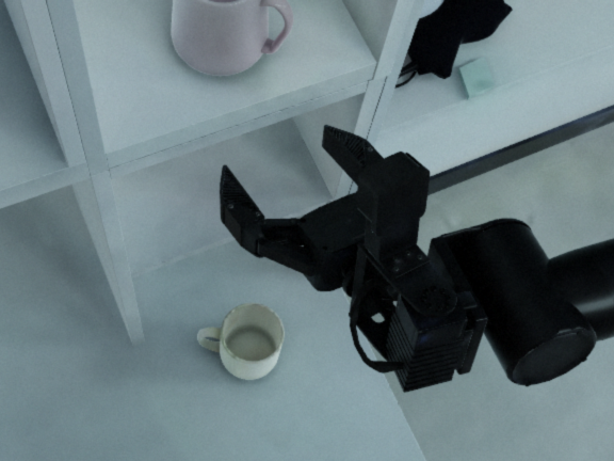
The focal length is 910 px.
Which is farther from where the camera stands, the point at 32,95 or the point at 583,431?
the point at 583,431

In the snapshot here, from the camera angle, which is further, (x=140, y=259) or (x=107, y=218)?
(x=140, y=259)

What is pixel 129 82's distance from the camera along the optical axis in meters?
0.786

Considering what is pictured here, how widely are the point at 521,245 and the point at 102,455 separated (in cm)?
68.3

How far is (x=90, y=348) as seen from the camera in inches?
48.55

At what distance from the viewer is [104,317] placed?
1.253 m

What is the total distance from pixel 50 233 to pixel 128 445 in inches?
12.94

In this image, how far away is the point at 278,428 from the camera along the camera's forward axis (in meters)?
1.217

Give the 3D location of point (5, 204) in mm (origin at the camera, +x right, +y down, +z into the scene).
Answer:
(-254, -22, 756)

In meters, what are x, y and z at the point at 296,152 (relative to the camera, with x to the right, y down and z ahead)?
(-0.012, -0.095, 1.096)

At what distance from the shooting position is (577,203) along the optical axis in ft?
7.506

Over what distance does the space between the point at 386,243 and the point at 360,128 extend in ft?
0.882

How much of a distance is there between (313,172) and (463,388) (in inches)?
44.06

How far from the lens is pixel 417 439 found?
2005 mm

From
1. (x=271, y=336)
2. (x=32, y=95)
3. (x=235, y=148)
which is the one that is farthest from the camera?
(x=271, y=336)

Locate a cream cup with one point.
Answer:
[242, 326]

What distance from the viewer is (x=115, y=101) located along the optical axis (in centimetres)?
77.7

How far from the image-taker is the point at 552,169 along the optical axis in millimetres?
2321

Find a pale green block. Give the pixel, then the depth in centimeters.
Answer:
(478, 70), 187.3 centimeters
